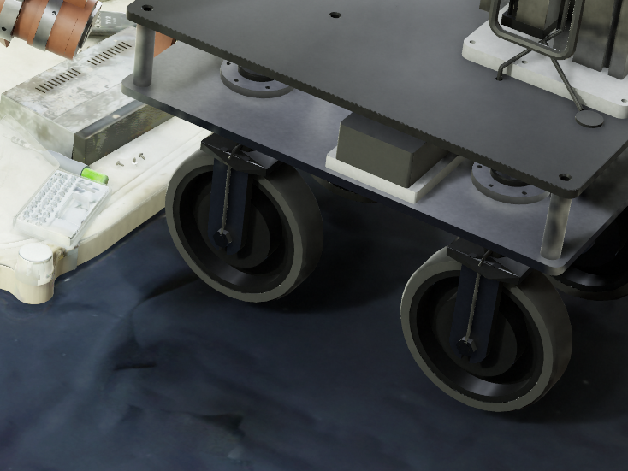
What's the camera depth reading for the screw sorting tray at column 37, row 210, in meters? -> 2.72
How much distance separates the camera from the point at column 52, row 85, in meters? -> 2.91
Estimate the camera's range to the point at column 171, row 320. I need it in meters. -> 2.66
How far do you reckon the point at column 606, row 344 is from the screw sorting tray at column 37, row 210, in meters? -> 0.67
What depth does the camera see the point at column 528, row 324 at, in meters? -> 2.49
